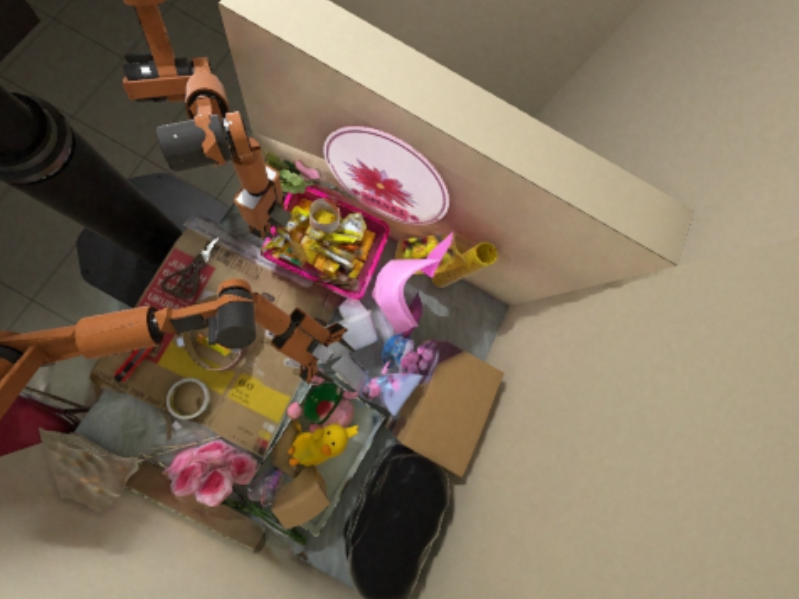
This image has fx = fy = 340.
the black plastic bag @ (x=384, y=539)_width: 0.199 m
the pink rose bouquet @ (x=209, y=478) distance from lens: 0.765 m
distance from camera to the oval flower sign @ (x=377, y=167): 0.699 m
